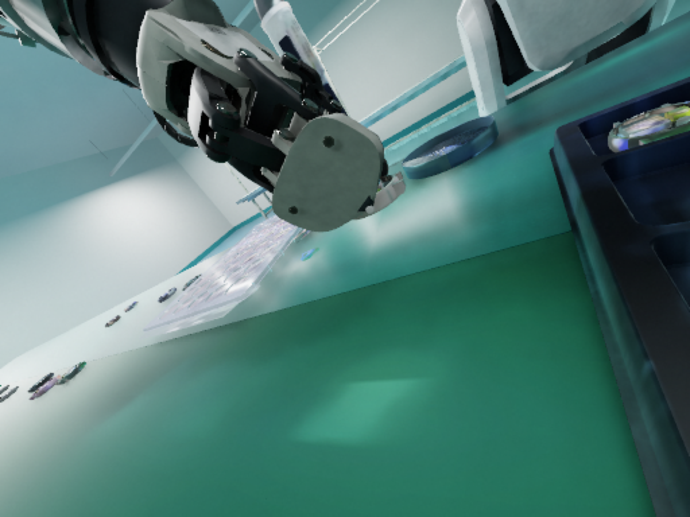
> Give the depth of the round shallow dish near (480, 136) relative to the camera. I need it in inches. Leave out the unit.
10.2
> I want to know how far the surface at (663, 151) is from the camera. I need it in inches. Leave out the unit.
4.6
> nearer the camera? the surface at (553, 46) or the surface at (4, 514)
surface at (4, 514)
